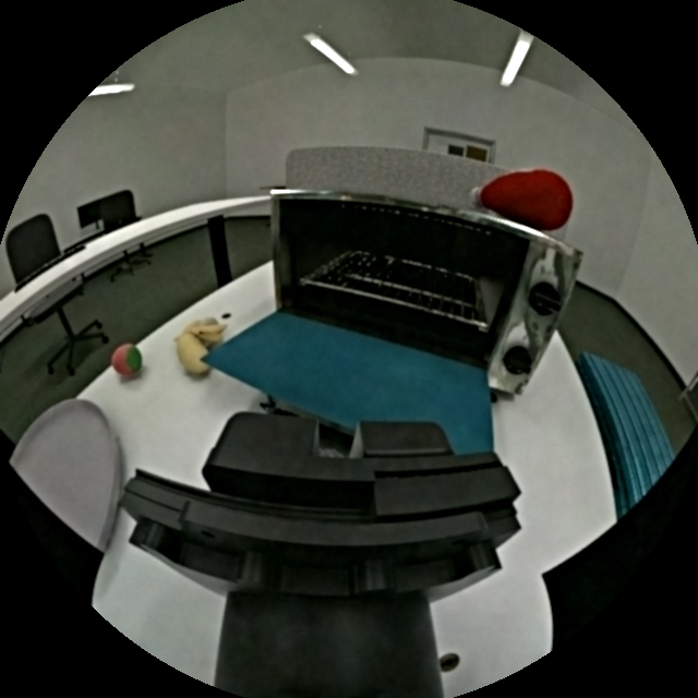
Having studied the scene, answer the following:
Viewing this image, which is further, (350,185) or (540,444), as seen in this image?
(350,185)

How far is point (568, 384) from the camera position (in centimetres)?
30.9

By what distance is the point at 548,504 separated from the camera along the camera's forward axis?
16.7 centimetres

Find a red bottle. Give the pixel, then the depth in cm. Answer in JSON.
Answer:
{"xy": [539, 211], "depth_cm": 18.2}

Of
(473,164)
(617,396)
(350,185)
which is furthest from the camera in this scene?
(350,185)

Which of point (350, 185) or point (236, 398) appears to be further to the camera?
point (350, 185)

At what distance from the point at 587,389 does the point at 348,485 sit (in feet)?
1.91

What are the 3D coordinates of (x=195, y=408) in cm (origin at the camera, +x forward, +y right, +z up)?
(25.3, -18.1, -7.0)

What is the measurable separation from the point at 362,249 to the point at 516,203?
0.33 metres

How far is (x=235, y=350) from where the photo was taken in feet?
0.81

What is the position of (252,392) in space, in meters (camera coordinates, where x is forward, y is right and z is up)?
(0.282, -0.115, -0.051)

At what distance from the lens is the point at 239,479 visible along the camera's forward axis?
0.122 feet

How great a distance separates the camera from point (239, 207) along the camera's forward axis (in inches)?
30.91

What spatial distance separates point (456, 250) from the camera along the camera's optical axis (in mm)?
418

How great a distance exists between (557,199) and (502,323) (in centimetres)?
15.8

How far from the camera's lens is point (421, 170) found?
468mm

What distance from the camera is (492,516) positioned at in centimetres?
3.6

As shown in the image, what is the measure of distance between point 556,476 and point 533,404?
113 millimetres

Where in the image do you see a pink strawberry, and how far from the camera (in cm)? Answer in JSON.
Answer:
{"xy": [128, 366], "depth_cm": 25.6}
